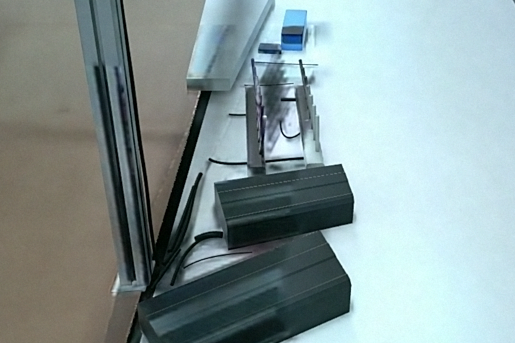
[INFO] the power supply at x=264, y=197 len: 0.7 feet
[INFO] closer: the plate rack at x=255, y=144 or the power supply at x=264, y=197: the power supply
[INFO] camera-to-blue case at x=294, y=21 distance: 6.0 feet
